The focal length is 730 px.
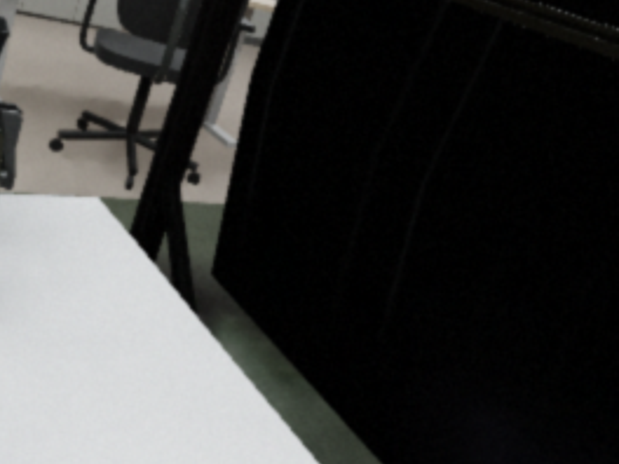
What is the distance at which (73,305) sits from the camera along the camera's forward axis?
0.64 metres

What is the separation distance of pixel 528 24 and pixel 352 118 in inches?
25.35

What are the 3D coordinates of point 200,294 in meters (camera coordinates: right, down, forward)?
(-0.333, 0.188, 2.201)

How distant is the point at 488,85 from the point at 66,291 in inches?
40.92

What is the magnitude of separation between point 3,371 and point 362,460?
1.39m

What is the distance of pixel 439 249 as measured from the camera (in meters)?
1.59

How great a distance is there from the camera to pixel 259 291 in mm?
2122

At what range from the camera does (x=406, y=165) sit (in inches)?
64.39

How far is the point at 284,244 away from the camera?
2007 mm

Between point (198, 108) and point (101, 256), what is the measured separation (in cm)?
111.4

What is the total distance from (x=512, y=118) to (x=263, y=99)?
28.84 inches

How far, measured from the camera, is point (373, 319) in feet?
5.87

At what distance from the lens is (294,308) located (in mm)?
2013

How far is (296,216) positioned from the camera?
1.96m

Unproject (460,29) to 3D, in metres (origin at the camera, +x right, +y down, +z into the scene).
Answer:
(0.286, -0.404, 1.531)

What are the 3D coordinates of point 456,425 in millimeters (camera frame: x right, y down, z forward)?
(280, 390, 1620)

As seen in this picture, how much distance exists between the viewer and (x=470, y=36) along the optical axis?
5.027 ft

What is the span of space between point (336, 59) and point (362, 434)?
0.90 m
